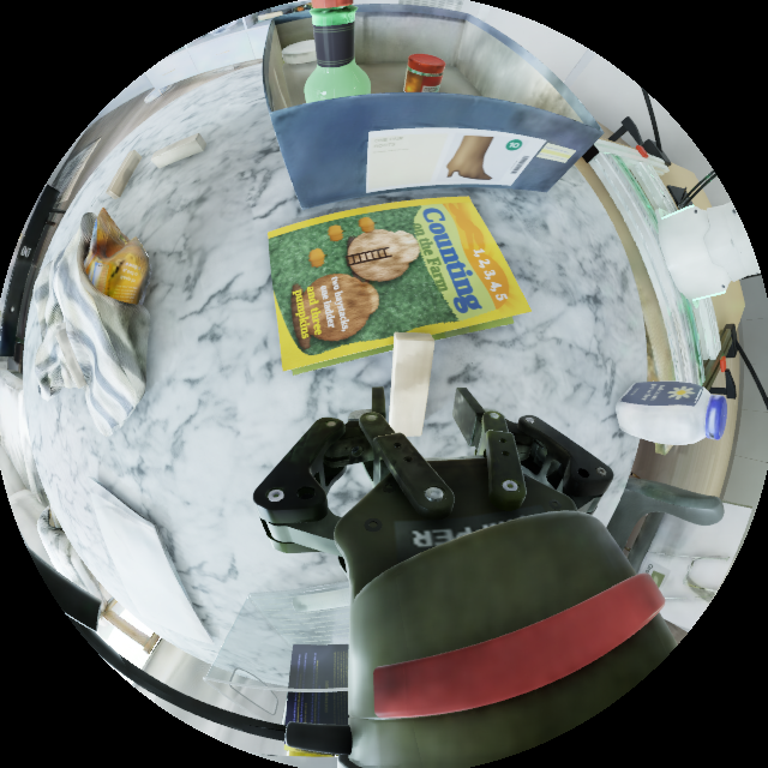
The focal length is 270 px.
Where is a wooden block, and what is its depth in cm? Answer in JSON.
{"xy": [405, 389], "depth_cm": 18.2}
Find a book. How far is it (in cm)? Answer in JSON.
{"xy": [376, 275], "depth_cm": 19.5}
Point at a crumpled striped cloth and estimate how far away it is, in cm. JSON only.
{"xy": [107, 325], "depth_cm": 13.5}
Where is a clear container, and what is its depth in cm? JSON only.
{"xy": [303, 659], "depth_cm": 12.1}
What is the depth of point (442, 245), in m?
0.198
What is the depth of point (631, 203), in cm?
22.5
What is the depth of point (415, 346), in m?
0.167
